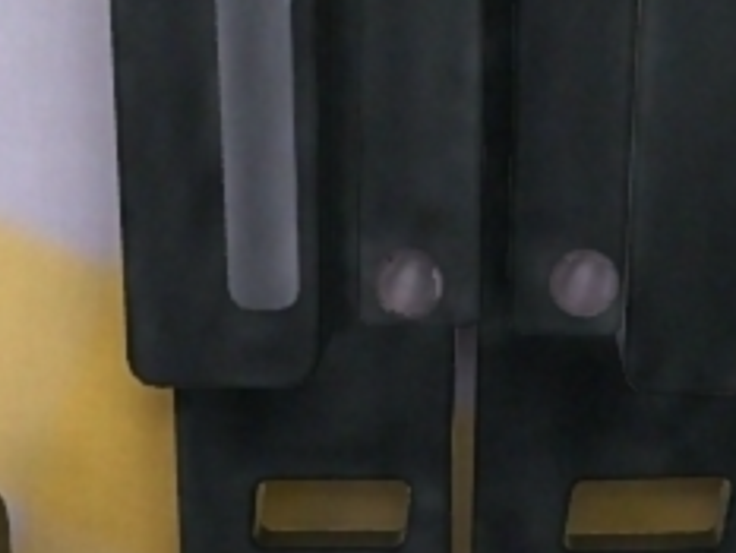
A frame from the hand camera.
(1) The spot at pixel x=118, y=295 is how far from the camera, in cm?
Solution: 16.9 cm
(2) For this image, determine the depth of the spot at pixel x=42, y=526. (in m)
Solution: 0.176 m
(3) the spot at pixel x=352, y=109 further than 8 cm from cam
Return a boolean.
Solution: true
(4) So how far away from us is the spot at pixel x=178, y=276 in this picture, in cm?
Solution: 15.0 cm
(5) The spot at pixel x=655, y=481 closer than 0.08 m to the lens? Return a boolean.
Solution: false
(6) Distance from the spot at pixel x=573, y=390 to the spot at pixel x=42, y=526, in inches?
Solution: 2.3 in
